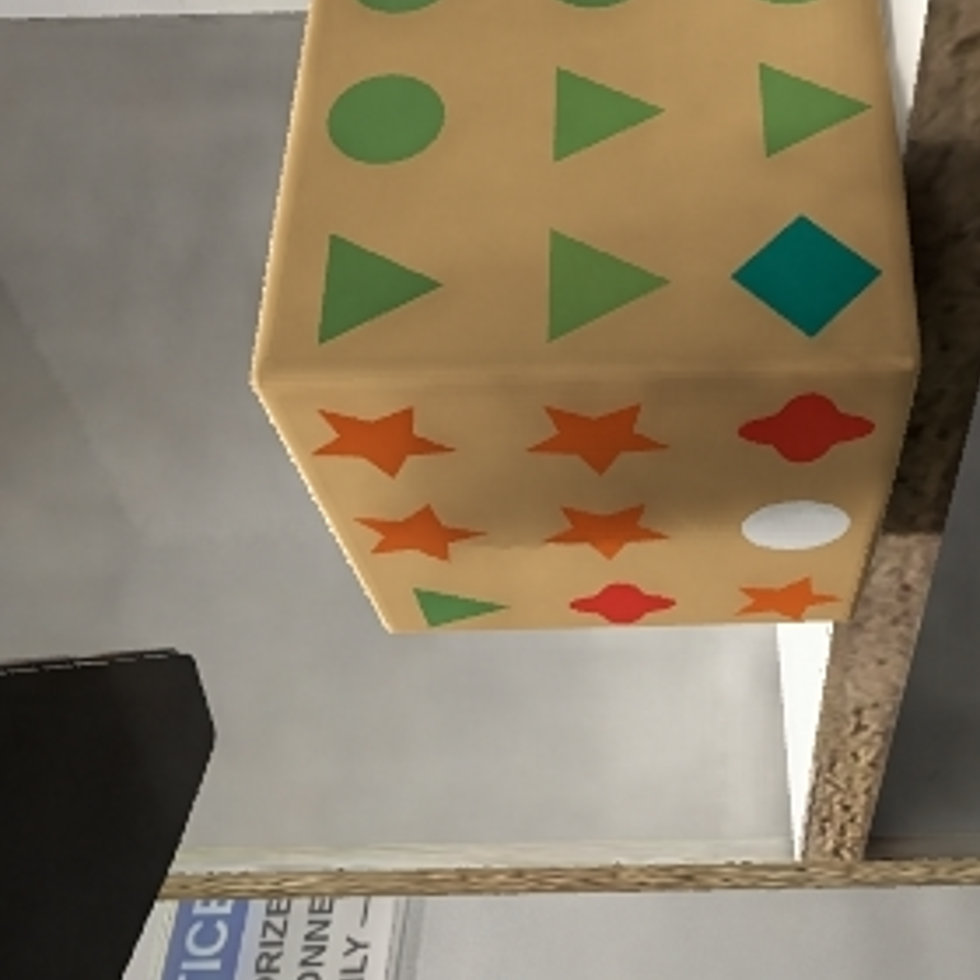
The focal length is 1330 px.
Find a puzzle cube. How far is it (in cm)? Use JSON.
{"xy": [516, 201], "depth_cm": 11.9}
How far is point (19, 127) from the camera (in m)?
0.398
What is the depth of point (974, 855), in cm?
24.9
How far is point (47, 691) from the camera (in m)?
0.094
